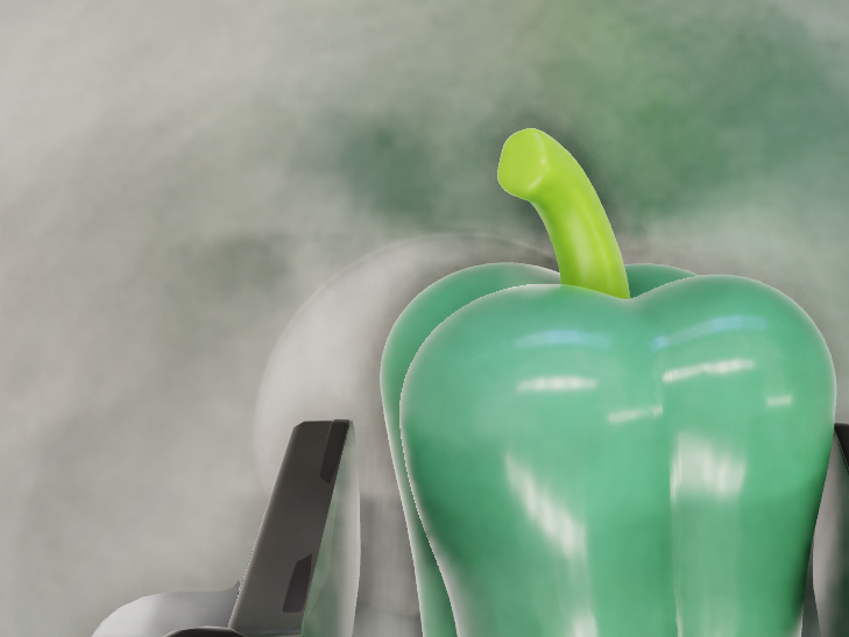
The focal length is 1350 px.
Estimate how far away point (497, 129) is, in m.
0.16
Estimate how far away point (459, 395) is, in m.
0.13
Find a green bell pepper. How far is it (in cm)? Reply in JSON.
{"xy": [601, 389], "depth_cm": 12.6}
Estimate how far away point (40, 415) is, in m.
0.15
